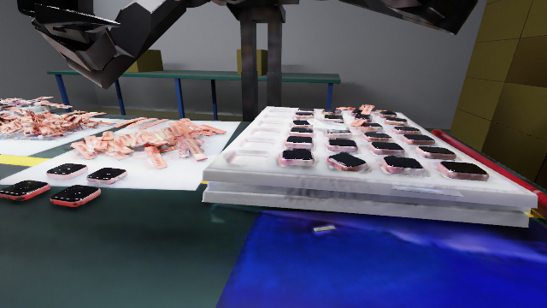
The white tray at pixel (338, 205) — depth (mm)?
277 mm.
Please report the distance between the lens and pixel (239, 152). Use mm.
359 mm.
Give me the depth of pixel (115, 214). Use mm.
277 mm.
